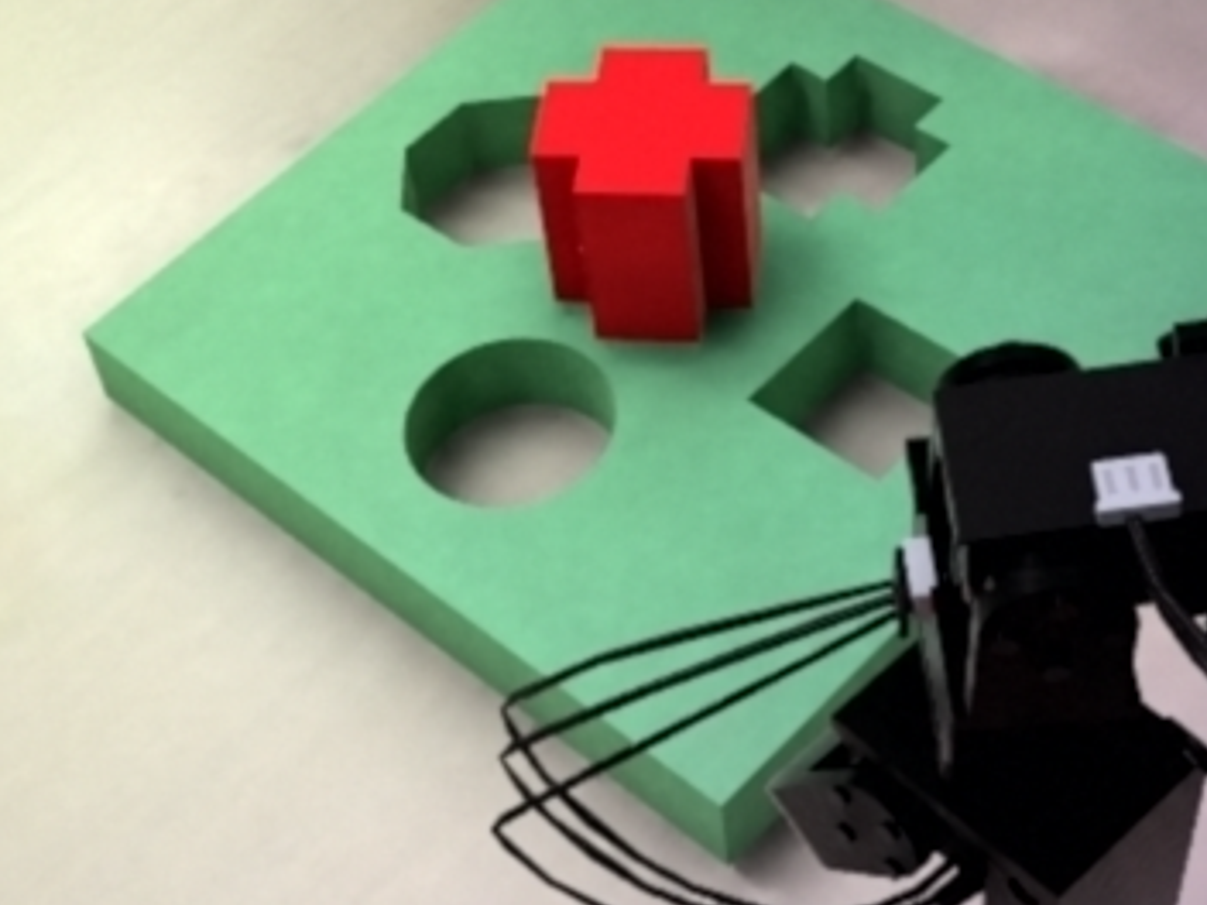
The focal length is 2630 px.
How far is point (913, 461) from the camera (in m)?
0.331
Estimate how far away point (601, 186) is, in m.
0.480
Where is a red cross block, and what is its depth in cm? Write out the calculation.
Pixel: (690, 238)
Edge pixels: (646, 48), (646, 342)
Size in pixels = 342 - 48 = 294 px
Physical size ~ 5.6 cm
Depth = focal length * physical size / size in pixels = 2630 * 5.6 / 294 = 50.1 cm
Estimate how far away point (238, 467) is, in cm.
51.9
